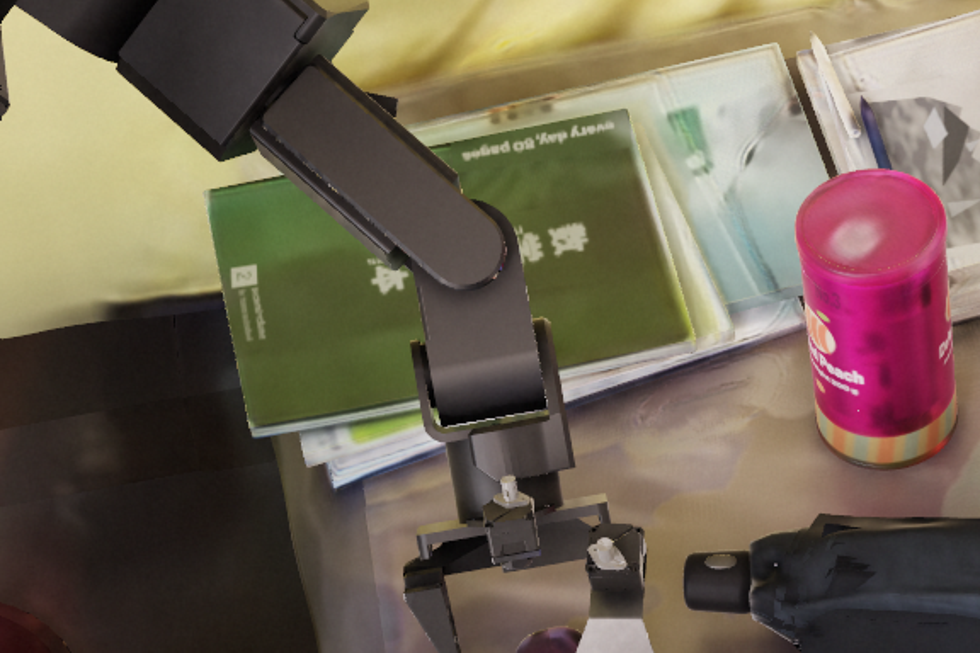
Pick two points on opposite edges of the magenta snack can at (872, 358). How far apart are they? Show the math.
True size: about 7.7 cm
Opposite edges: (811, 363), (952, 353)
Size in the image = sqrt((952 - 811)^2 + (363 - 353)^2) = 141 px
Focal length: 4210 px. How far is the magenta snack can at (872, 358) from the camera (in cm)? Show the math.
Distance from the camera = focal length * true size / size in the image = 4210 * 7.7 / 141 = 229.9 cm
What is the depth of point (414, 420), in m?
2.37
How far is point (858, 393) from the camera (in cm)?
230.2
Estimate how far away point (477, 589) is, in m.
2.32
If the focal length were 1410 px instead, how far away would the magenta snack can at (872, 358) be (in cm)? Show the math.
Distance from the camera = focal length * true size / size in the image = 1410 * 7.7 / 141 = 77.0 cm
